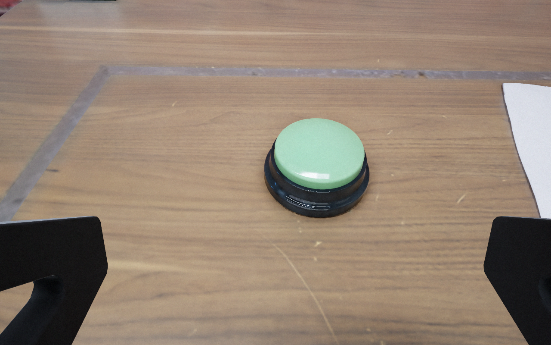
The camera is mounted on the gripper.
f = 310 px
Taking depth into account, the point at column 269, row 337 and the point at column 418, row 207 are 5.9 in apart.
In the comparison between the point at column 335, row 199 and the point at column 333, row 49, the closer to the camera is the point at column 335, row 199.
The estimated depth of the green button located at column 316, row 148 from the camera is 9.2 in.
